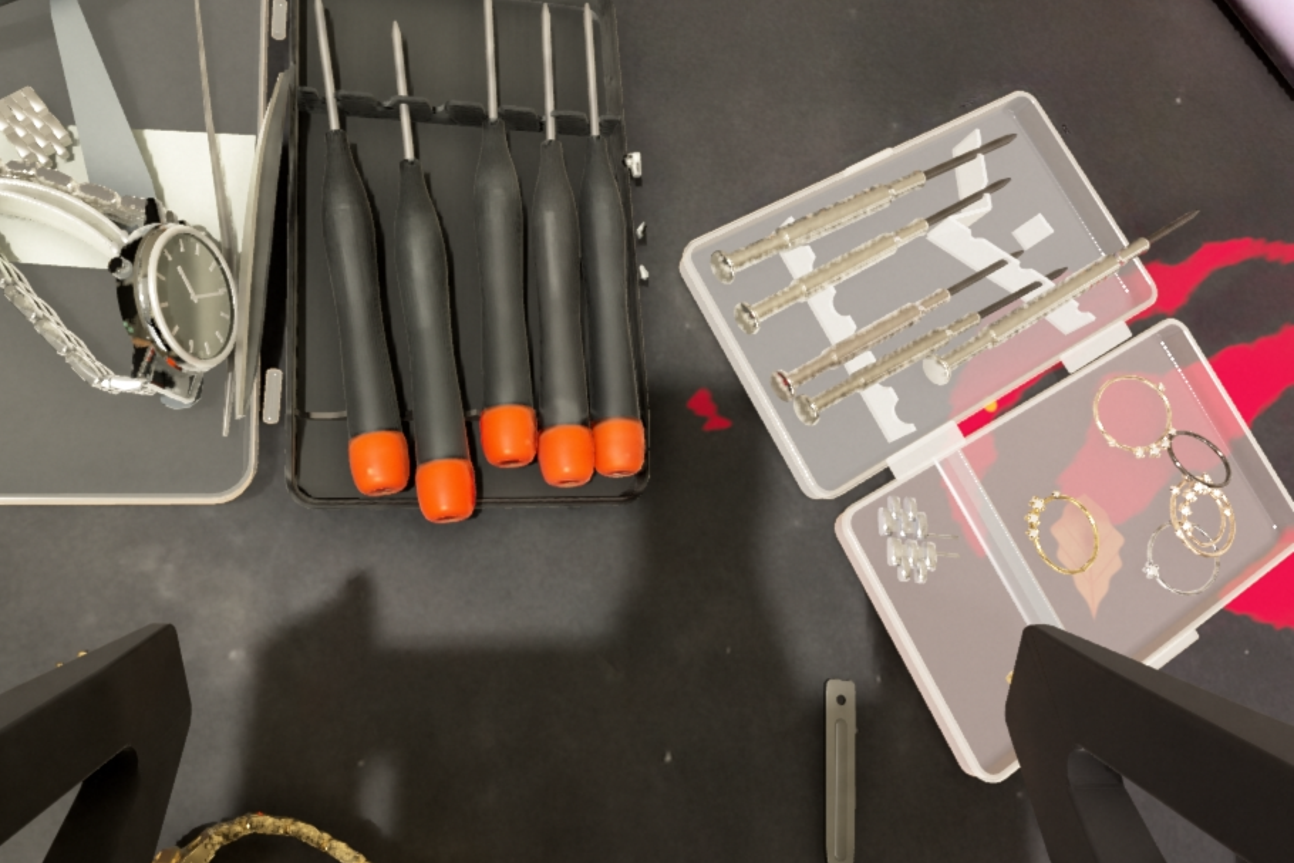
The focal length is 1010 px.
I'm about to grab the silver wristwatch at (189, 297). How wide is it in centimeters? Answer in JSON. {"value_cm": 3.1}
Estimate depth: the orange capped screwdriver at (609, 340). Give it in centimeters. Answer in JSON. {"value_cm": 21.3}
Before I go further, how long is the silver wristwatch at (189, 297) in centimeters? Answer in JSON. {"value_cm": 5.5}
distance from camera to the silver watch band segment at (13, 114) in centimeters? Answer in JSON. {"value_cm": 20.1}
